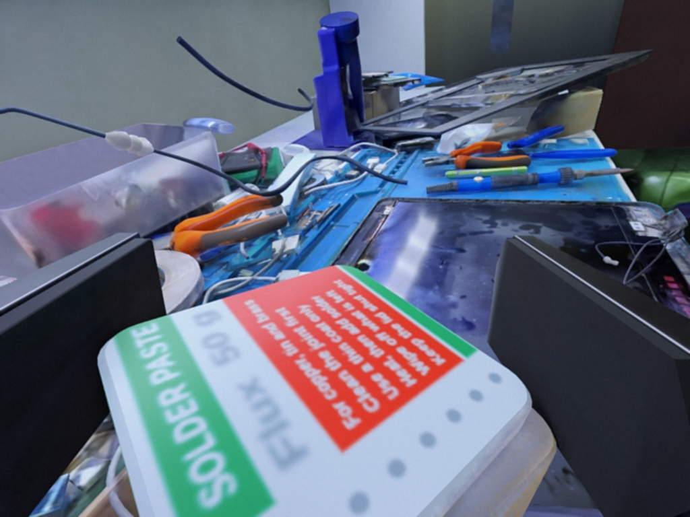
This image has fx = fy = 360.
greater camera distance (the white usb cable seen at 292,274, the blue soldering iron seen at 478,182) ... The blue soldering iron
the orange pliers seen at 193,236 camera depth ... 278 millimeters
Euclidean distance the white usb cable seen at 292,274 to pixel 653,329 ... 239 millimeters
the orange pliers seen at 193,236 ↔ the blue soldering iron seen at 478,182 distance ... 281 millimeters
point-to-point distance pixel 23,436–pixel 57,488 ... 146 millimeters
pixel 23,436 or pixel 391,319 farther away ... Pixel 391,319
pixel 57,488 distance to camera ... 143 millimeters
